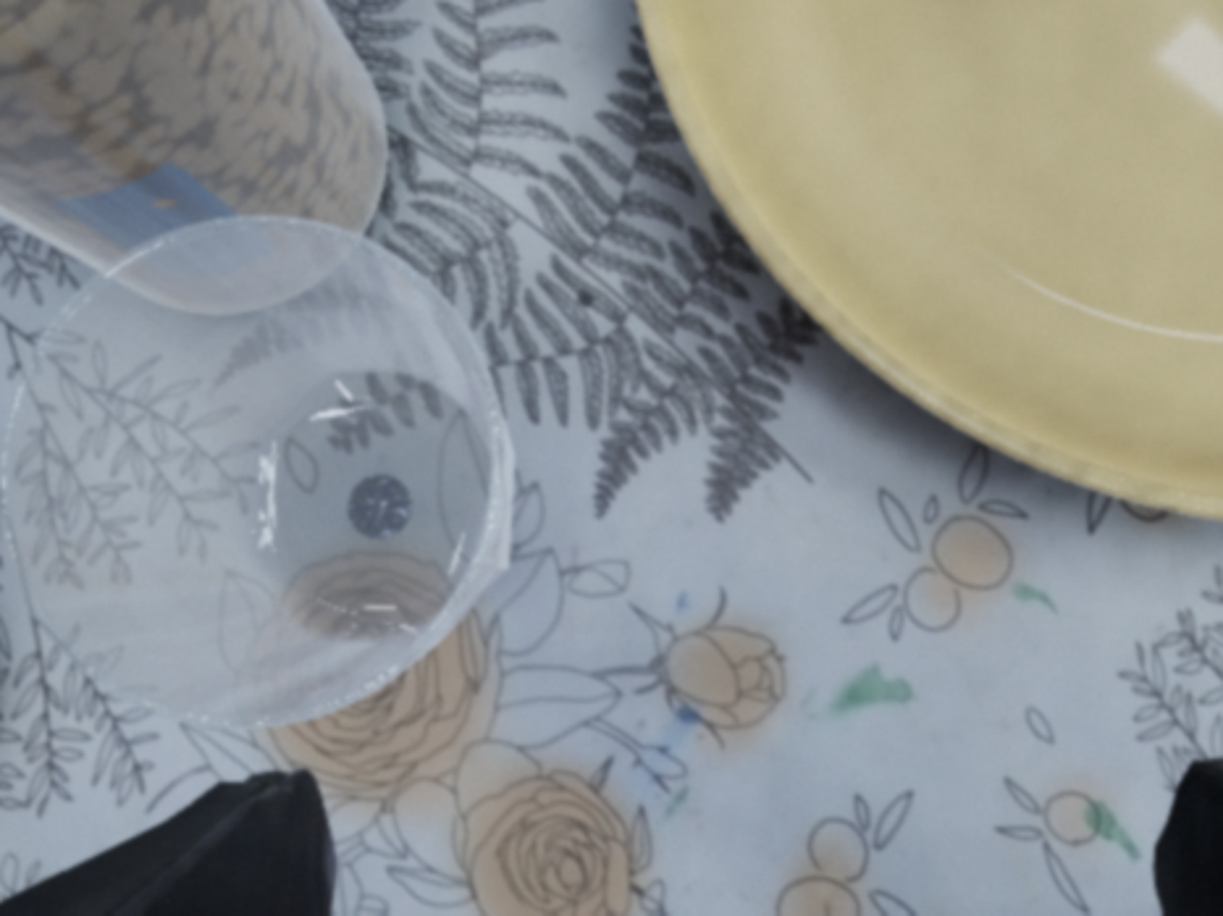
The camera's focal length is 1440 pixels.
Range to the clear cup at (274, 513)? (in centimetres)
I'd estimate 23 centimetres.
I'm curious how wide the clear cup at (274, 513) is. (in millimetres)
Roughly 60 millimetres.
